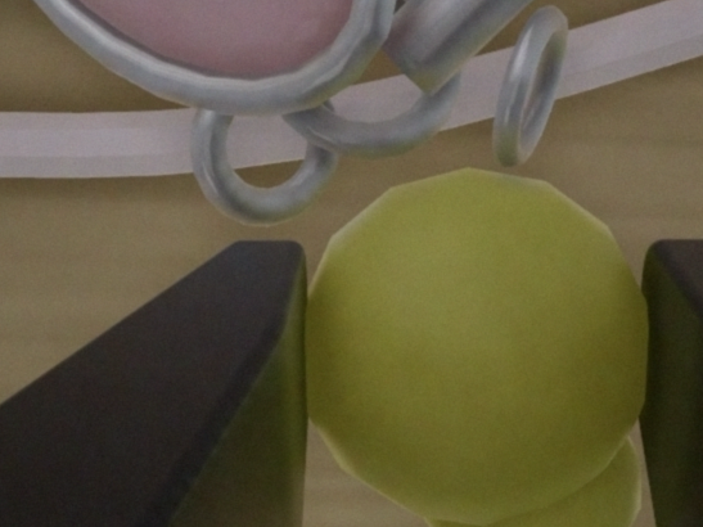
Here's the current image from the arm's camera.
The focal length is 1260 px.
How far apart are the spot at (478, 462) and the spot at (589, 338) in real space, point to point (centimeters)?
=> Around 0.9 cm.
How far apart are the spot at (84, 115) and the spot at (126, 368) in real space, point to point (centimeters)?
=> Around 5.3 cm.
How far apart are the spot at (440, 125) and the spot at (653, 369) in real space, point to point (centimeters)?
=> Around 1.9 cm.
Give the depth of the spot at (478, 462) relative to the camera. [centimeters]
=> 6.8 cm or so.
Is the spot at (84, 115) at a shallower depth than the spot at (653, 369)? Reply YES or NO.
=> NO
quick q: the spot at (126, 368) under 2.3 cm from the cam? Reply YES or NO.
=> NO
camera to the spot at (589, 338) distance pls
[centimeters]
=> It's roughly 6.8 cm from the lens.
Can you tell how far the spot at (631, 283) is from the camera (centimeters)?
=> About 7.2 cm from the camera.
